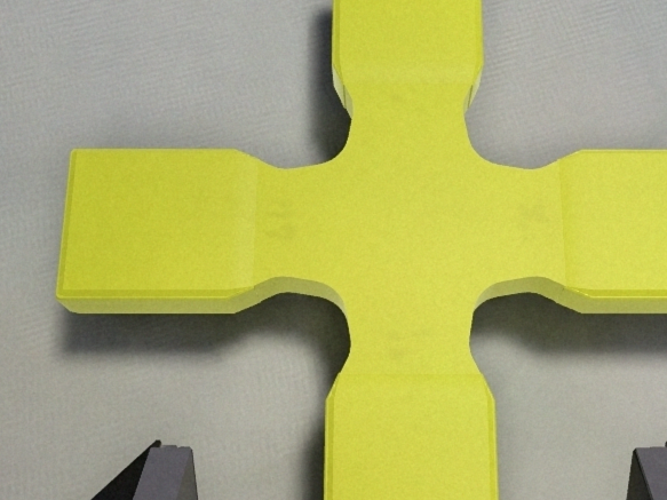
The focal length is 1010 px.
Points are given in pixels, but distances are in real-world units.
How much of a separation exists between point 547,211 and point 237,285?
0.194ft

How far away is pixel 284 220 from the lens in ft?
0.618

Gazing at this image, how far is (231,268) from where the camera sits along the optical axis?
185 millimetres

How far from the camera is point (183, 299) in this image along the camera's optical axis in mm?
185

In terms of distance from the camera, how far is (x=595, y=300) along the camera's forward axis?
7.14 inches

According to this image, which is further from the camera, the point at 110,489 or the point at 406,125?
the point at 406,125

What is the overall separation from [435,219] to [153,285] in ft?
0.174

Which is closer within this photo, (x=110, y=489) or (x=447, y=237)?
(x=110, y=489)

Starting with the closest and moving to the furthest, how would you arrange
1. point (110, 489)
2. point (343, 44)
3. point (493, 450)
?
point (110, 489) < point (493, 450) < point (343, 44)

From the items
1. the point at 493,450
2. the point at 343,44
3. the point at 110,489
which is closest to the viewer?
the point at 110,489

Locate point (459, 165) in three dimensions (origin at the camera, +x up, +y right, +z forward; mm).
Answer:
(16, 24, 190)

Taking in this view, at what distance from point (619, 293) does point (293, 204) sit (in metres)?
0.062

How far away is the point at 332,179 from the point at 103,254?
44mm

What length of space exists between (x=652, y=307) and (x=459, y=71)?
0.192ft

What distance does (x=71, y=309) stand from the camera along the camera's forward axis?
0.633 ft

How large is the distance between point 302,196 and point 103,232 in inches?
1.46

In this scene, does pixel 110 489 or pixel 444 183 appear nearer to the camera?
pixel 110 489

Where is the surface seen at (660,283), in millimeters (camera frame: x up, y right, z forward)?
(-6, 60, 180)

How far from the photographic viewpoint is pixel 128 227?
0.618 ft

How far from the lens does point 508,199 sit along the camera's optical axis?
188 millimetres

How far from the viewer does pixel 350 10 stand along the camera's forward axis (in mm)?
200

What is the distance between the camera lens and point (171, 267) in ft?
0.609

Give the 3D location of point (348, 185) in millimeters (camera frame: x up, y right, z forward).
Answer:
(12, 3, 190)
